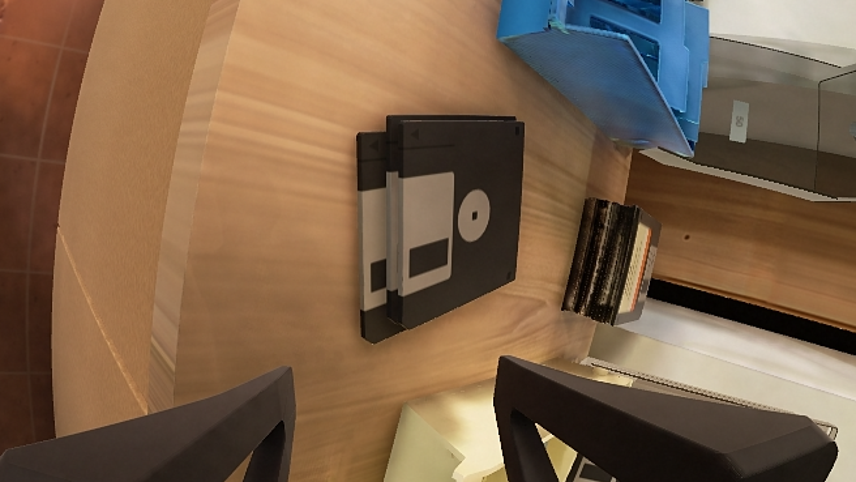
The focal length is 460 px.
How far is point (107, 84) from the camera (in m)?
0.433
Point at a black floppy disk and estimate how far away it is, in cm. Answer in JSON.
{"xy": [480, 212], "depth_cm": 22.7}
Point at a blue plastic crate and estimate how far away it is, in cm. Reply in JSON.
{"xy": [619, 68], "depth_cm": 21.6}
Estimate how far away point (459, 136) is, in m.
0.205
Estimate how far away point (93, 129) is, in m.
0.466
